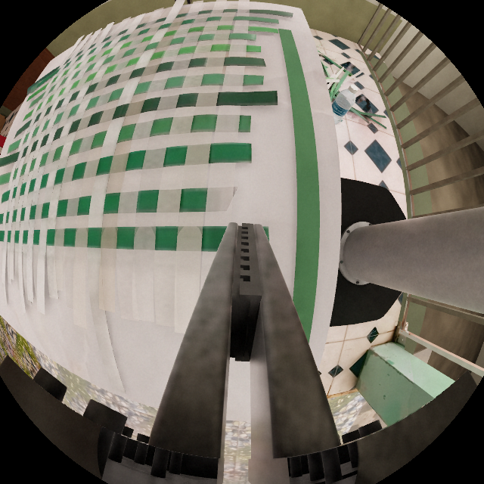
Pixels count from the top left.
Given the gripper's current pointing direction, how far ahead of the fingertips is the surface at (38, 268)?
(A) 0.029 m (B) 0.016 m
(A) 0.029 m

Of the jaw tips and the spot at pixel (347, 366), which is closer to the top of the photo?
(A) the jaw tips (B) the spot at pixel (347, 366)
(A) the jaw tips

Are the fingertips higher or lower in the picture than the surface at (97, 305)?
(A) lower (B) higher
(B) higher

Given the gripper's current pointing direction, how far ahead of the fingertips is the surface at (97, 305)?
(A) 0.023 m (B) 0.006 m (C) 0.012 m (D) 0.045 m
(A) 0.023 m

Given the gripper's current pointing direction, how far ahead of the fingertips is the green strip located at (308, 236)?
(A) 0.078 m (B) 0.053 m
(B) 0.053 m

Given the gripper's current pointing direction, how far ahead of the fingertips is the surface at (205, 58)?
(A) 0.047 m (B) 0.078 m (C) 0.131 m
(C) 0.131 m

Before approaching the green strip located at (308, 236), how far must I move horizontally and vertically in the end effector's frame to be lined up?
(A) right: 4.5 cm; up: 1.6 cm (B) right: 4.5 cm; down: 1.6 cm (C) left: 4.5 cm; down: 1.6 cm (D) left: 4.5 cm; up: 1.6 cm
(B) right: 4.5 cm; down: 1.6 cm

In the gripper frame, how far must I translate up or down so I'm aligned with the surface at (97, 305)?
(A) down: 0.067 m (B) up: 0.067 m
(A) down: 0.067 m

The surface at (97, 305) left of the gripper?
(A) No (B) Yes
(B) Yes

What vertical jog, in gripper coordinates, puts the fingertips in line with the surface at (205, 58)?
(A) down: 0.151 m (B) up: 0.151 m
(B) up: 0.151 m

